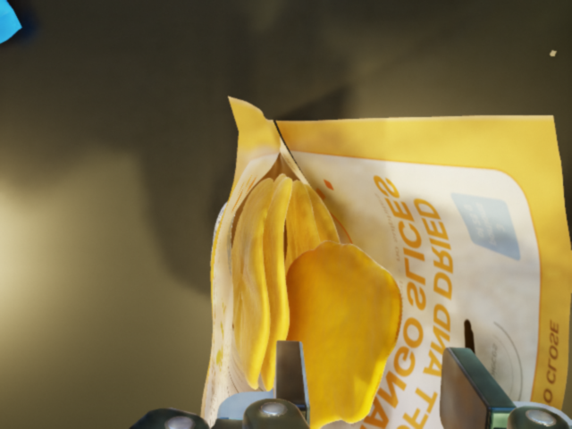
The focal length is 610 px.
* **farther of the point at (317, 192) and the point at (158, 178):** point at (158, 178)
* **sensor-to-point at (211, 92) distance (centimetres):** 29.7
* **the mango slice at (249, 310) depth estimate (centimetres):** 22.8
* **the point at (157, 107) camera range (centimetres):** 29.8
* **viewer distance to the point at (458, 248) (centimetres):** 17.5
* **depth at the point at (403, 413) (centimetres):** 19.6
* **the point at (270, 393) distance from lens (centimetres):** 13.9
